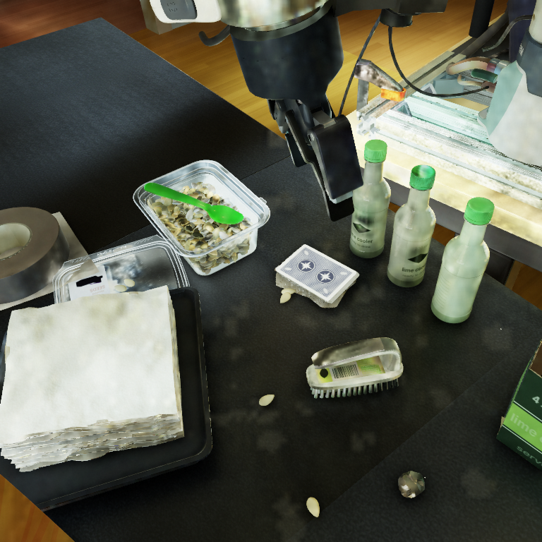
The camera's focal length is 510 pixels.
Query: How far back from the lens is the green spoon? Tell me briefly.
Result: Depth: 706 millimetres.
Query: Along whichever side is longest, how long is the white brush at (x=375, y=353)? Tell me briefly.
Result: Probably 101 millimetres.
Query: Find the distance between the bottle at (x=373, y=231) and the camera. Answer in a sentence.
Result: That's 659 millimetres.
